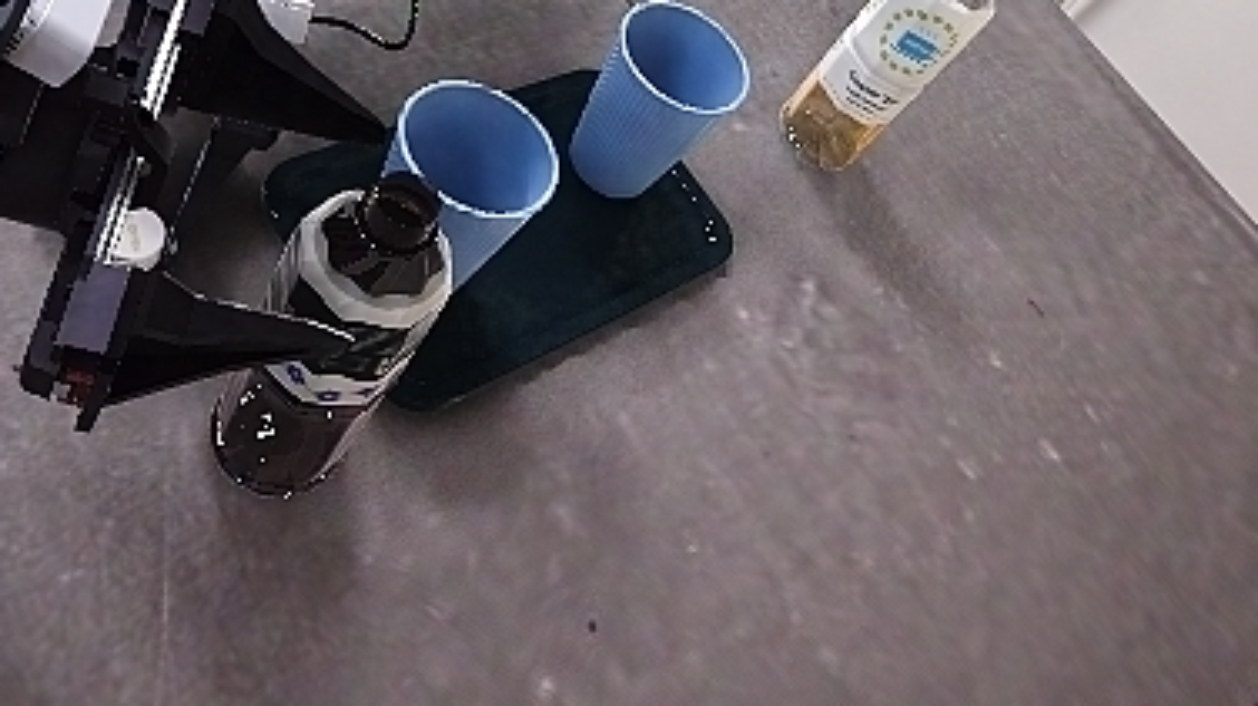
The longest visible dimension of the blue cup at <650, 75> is 12.3 centimeters.
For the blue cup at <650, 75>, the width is 7.3 centimeters.
